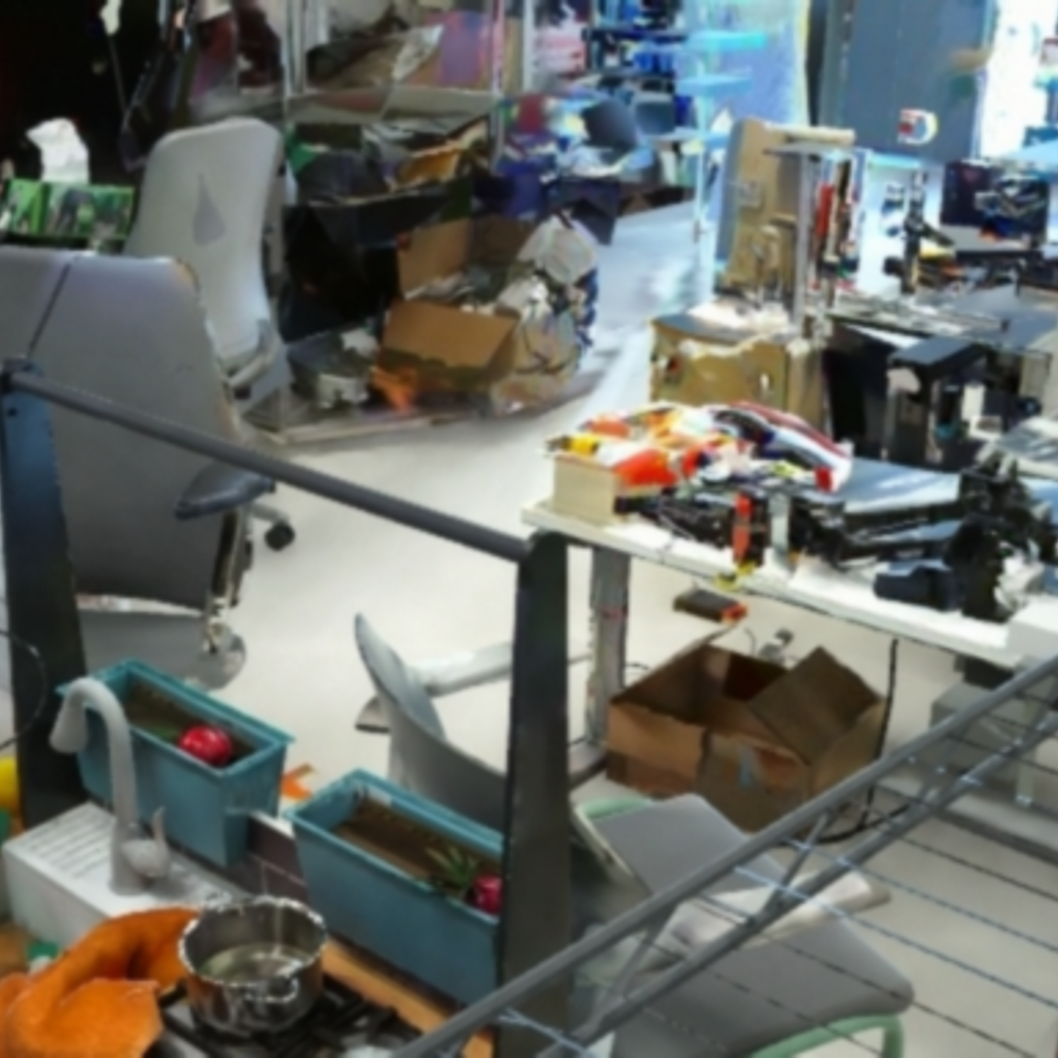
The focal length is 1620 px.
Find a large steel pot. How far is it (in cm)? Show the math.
Position in the image: (238, 965)
Endpoints: (181, 959), (322, 968)
Span in the image = sqrt((322 - 181)^2 + (968 - 959)^2) = 141 px
True span: about 12.9 cm
Depth = focal length * true span / span in the image = 1620 * 12.9 / 141 = 148.2 cm
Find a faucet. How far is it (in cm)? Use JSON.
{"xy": [73, 731], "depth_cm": 164.5}
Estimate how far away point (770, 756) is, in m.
2.76
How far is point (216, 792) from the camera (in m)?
1.56
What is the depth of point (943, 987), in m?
2.45
